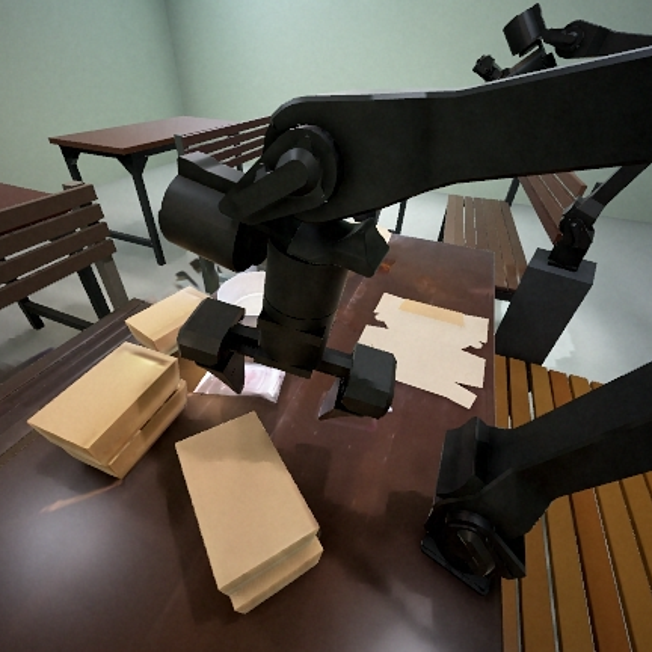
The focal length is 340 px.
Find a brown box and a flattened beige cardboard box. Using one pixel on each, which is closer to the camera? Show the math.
Brown box: at (248, 506), depth ≈ 27.8 cm
Flattened beige cardboard box: at (418, 325), depth ≈ 63.3 cm
Compare the depths: 27.8 < 63.3
Closer: brown box
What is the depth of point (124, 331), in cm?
101.3
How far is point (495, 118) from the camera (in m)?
0.131
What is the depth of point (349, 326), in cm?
62.8
